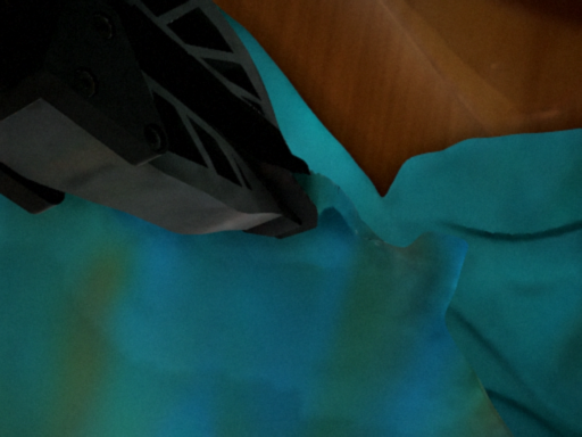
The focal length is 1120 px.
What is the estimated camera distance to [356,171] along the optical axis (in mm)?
449

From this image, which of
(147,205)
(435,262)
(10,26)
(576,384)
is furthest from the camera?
(576,384)

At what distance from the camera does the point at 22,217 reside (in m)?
0.29

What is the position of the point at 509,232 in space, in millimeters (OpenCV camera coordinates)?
(87, 6, 446)

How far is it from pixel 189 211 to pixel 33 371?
3.16 inches

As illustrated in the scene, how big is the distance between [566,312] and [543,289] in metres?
0.01

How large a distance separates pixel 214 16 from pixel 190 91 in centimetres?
1.9

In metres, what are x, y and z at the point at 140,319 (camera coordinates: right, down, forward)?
(-0.040, 0.027, 0.295)

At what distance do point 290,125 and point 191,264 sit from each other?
0.17 m

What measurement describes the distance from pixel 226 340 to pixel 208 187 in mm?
66

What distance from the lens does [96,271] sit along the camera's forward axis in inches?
11.45

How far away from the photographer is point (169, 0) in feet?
0.86

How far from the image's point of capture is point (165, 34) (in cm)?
24.7

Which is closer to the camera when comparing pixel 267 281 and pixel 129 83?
pixel 129 83

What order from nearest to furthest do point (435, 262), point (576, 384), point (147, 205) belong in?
point (147, 205) < point (435, 262) < point (576, 384)

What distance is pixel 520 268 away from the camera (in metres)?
0.44

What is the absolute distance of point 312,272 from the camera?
0.967ft

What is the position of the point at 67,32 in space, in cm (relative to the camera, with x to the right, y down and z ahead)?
(-4.2, -3.5, 21.2)

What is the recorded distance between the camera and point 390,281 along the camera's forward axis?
0.965ft

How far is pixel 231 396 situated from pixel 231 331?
1.8cm

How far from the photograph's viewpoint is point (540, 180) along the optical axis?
1.482 feet

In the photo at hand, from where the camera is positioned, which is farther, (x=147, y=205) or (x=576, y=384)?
(x=576, y=384)

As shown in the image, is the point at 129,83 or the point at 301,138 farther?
the point at 301,138
